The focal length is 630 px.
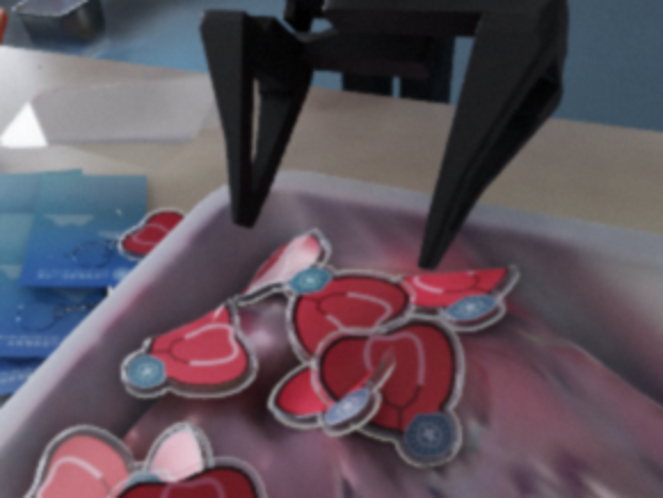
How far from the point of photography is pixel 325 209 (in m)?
0.31

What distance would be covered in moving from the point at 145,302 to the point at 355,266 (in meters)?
0.10

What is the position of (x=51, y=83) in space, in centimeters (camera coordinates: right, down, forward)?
(-29.1, -17.2, 62.8)

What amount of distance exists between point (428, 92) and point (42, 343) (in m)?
0.79

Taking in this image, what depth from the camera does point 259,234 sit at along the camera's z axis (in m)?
0.32

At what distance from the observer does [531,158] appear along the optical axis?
46.6 centimetres

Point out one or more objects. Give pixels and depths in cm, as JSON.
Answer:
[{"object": "loose red heart", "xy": [211, 359], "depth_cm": 24.9}]

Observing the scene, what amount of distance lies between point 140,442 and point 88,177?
11.19 inches

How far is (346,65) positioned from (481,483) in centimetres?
17.2

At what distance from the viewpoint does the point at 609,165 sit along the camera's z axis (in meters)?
0.45

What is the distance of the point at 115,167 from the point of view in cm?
50.0

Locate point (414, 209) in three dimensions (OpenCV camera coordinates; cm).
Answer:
(3.3, -1.6, 29.9)

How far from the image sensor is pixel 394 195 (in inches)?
12.12

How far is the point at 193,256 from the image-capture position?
292 millimetres

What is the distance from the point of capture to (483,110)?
0.689 feet
